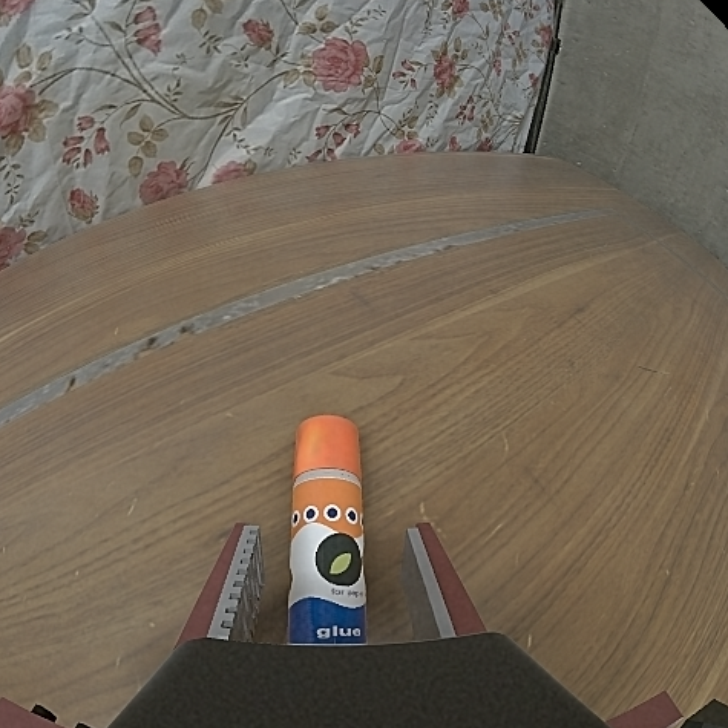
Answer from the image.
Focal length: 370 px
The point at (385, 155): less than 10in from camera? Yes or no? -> No.
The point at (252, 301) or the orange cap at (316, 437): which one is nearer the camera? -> The orange cap at (316, 437).
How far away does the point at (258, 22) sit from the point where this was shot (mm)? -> 291mm.
